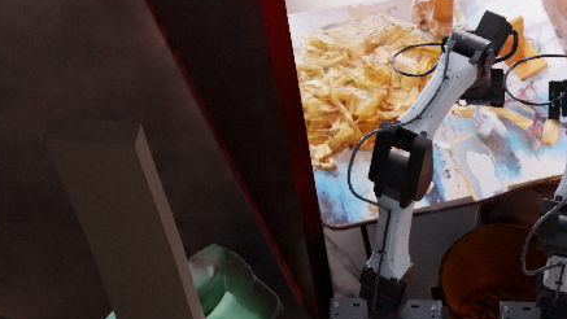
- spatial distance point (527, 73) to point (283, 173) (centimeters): 63
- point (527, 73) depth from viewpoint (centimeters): 268
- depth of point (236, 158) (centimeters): 302
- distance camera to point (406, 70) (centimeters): 268
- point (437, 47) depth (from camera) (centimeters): 273
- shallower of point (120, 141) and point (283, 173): point (120, 141)
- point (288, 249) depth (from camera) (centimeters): 278
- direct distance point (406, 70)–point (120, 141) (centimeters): 101
